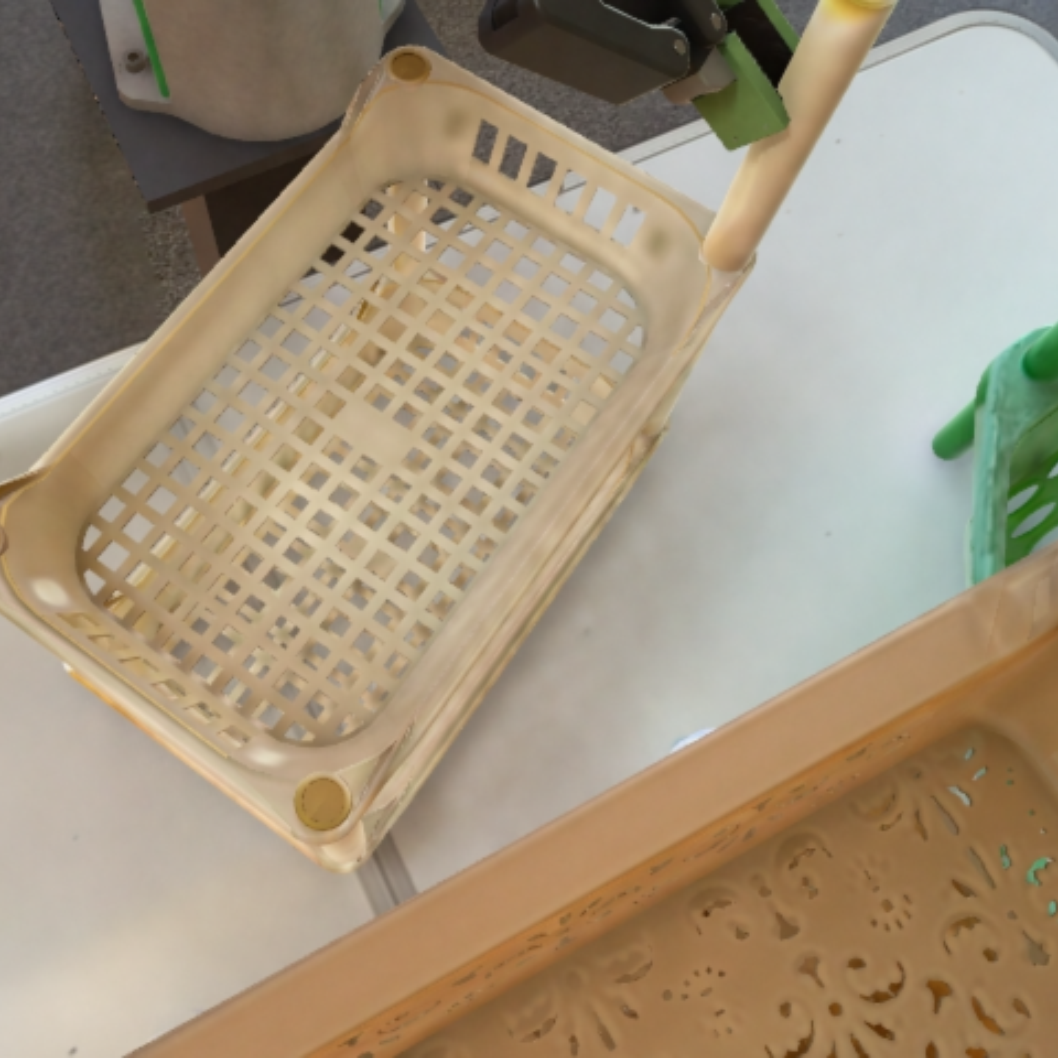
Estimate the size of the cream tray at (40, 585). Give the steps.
True size ≈ 28.7 cm
Opposite edges: (128, 710), (571, 130)
Size in pixels = sqrt((571 - 128)^2 + (710 - 130)^2) = 730 px
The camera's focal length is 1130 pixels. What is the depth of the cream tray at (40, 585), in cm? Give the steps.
Depth = focal length * true size / size in pixels = 1130 * 28.7 / 730 = 44.4 cm
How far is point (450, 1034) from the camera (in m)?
0.252
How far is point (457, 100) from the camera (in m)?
0.472
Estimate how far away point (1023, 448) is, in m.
0.538
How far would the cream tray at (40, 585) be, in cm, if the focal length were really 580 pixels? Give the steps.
Depth = focal length * true size / size in pixels = 580 * 28.7 / 730 = 22.8 cm
